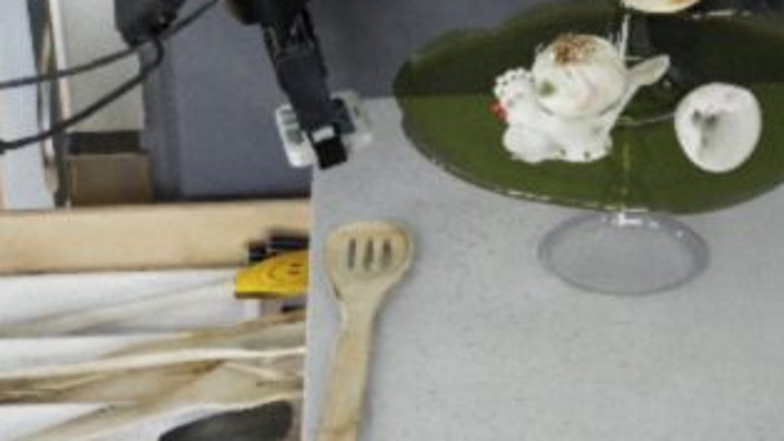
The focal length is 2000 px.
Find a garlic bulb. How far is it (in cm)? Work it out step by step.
Pixel: (593, 73)
Opposite edges: (586, 117), (607, 42)
Apparent size = sqrt((607 - 586)**2 + (117 - 42)**2) = 78 px
True size ~ 4.6 cm
Distance from the camera = focal length * true size / apparent size = 2000 * 4.6 / 78 = 117.9 cm
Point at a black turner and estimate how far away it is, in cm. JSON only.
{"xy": [257, 432], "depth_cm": 136.7}
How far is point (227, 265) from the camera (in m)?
1.61
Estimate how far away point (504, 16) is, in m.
1.54
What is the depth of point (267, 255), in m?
1.59
